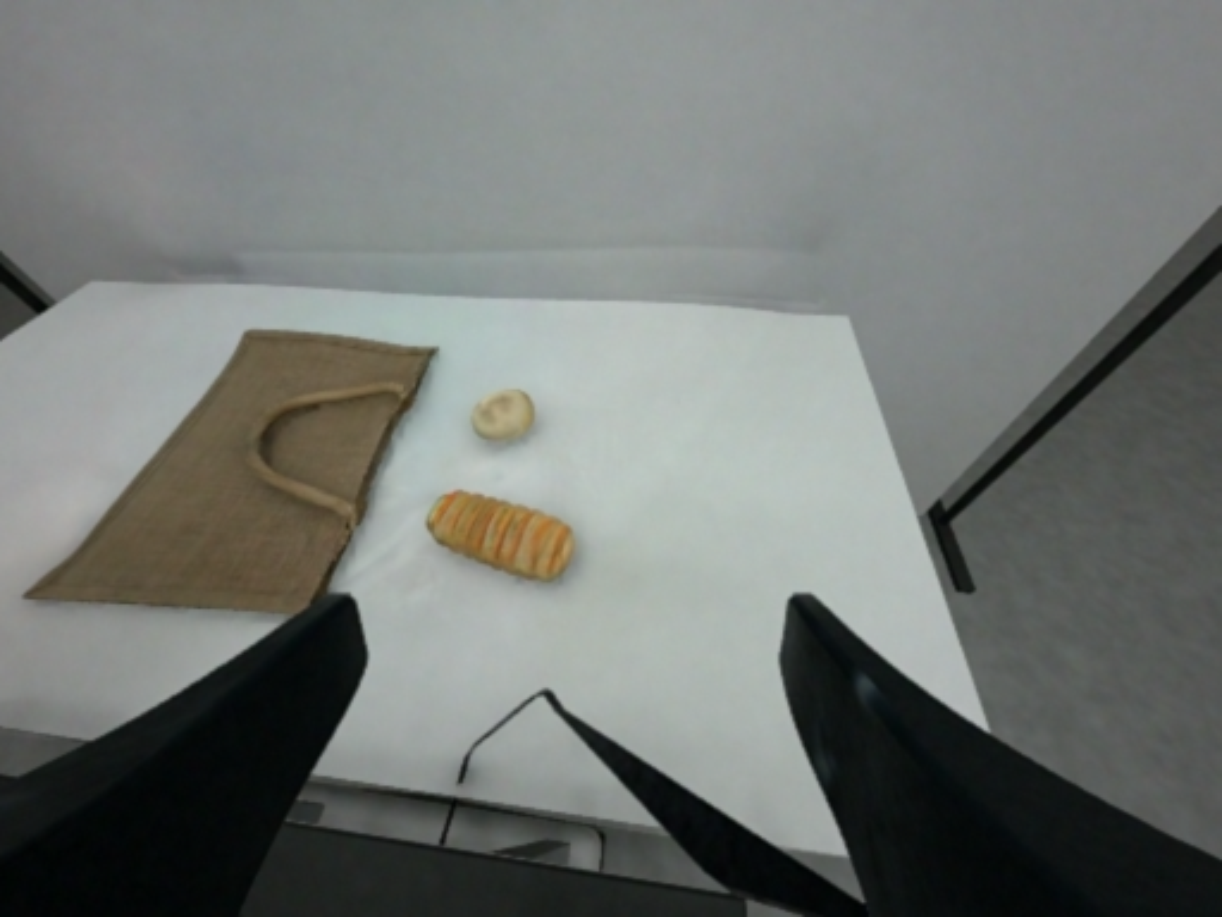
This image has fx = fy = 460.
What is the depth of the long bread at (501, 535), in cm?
45.7
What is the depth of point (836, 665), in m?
0.084
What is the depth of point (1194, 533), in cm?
125.9
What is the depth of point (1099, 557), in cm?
122.3
